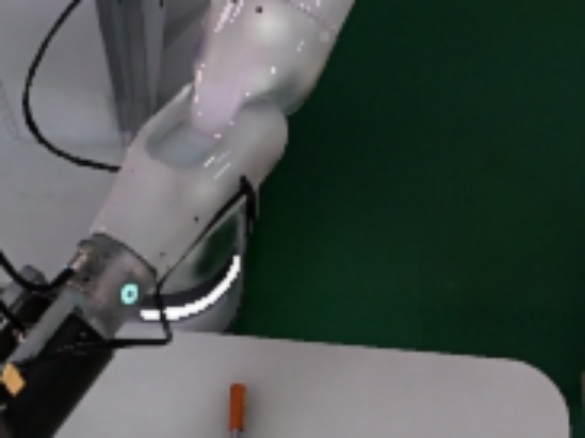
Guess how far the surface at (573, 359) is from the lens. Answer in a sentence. The z-distance from the camera to the surface at (573, 359) is 1.87 m.
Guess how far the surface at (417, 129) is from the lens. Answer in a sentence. The z-distance from the camera to the surface at (417, 129) is 2.08 m.
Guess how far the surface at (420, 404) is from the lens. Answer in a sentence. The z-distance from the camera to the surface at (420, 404) is 1.04 m.
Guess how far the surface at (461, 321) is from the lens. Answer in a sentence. The z-distance from the camera to the surface at (461, 321) is 1.90 m.
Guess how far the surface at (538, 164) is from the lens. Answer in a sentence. The z-distance from the camera to the surface at (538, 164) is 2.05 m.
